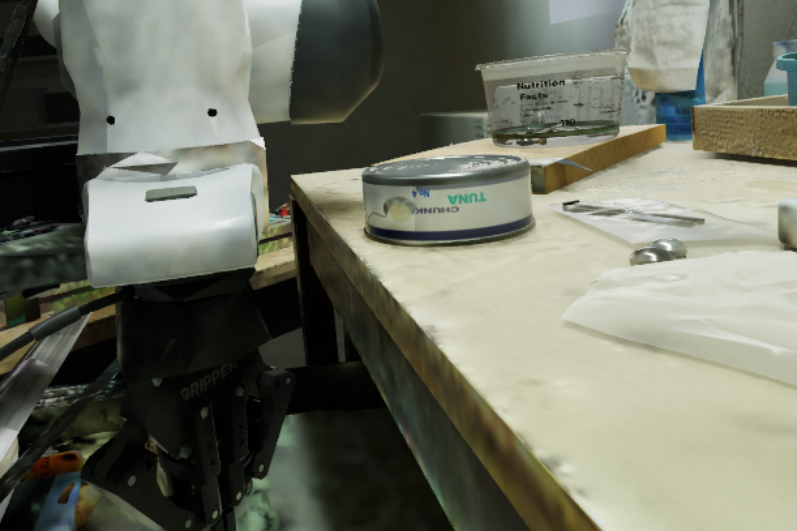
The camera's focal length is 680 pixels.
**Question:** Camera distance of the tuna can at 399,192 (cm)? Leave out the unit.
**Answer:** 31.8

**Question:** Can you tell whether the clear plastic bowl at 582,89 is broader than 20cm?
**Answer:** No.

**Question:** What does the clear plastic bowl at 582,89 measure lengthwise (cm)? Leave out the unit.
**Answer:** 9.6

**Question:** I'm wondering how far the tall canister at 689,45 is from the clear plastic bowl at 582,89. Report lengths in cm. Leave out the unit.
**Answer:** 18.3

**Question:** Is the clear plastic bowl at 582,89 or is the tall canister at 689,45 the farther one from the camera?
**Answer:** tall canister

